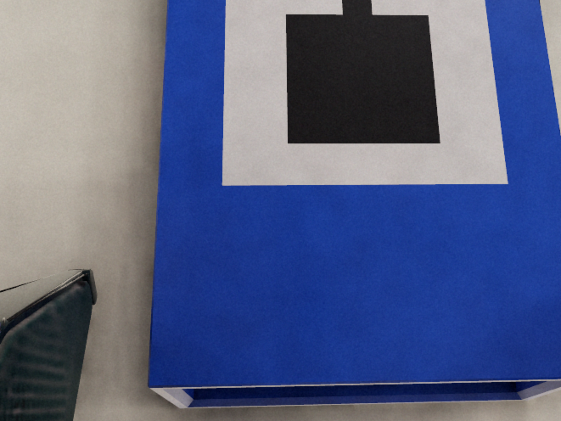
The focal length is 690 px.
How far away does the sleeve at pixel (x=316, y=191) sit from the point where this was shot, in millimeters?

about 105 mm

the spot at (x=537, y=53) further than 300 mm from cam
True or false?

false

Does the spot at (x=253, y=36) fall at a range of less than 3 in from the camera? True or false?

false

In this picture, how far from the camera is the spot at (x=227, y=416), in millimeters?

about 122 mm

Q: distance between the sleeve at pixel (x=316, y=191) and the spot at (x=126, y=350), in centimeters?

about 4.9 cm

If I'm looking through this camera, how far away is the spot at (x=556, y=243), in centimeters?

about 10.1 cm

